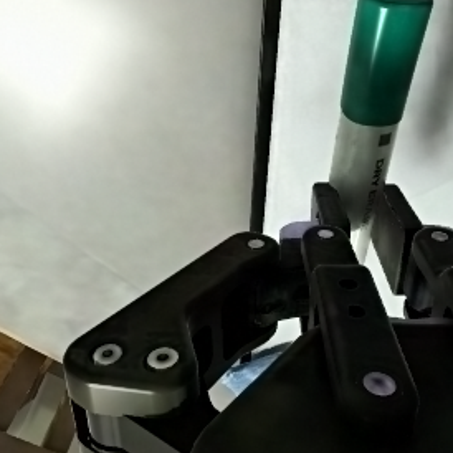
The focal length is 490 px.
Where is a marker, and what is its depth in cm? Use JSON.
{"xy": [371, 159], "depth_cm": 14.8}
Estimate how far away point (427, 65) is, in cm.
25.8
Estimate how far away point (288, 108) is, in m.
0.274
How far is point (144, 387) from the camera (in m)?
0.079
